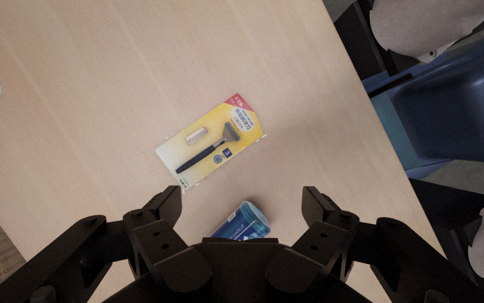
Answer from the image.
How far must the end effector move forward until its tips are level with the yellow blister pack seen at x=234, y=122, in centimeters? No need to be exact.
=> 24 centimeters
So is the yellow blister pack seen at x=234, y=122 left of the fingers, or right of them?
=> left
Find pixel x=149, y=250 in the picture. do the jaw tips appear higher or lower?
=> higher
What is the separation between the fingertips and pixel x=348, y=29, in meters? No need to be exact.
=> 0.45 meters
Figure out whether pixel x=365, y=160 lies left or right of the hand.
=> right
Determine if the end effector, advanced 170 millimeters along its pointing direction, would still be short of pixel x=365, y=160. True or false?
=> true
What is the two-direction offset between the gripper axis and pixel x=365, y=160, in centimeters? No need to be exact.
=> right: 24 centimeters, down: 4 centimeters
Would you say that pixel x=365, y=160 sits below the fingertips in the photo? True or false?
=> false
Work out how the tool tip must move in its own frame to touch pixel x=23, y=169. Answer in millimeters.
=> left: 381 millimeters, down: 42 millimeters, forward: 197 millimeters
